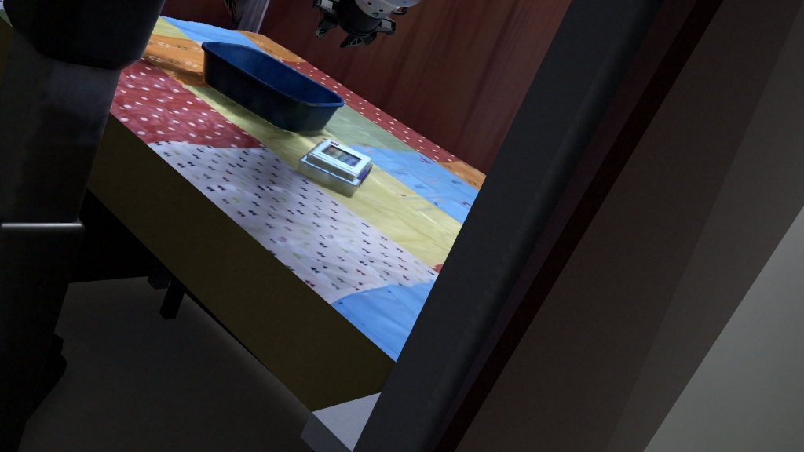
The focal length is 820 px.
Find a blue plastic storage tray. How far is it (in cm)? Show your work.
Position in the image: (247, 85)
Endpoints: (204, 51), (327, 122)
Size in the image = √((327 − 204)² + (122 − 51)²) = 142 px
Actual size ≈ 23.6 cm
Distance = focal length × actual size ÷ size in the image = 820 × 23.6 ÷ 142 = 136.3 cm
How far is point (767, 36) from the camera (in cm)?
61.5
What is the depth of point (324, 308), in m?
0.90
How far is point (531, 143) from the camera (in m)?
0.56
